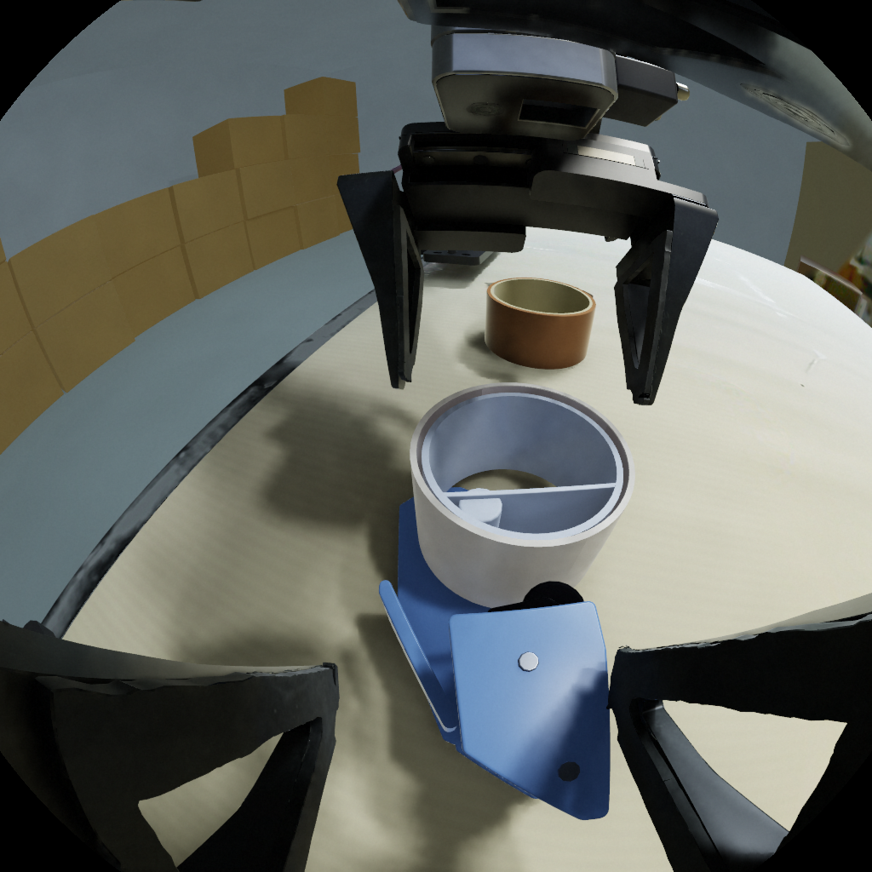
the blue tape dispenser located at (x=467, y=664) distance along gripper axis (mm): 9
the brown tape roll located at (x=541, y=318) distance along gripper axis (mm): 151
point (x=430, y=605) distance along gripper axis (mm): 68
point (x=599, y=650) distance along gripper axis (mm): 8
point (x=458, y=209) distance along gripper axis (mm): 52
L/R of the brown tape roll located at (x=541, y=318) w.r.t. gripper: right
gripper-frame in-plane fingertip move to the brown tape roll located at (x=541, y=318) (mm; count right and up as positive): [63, 157]
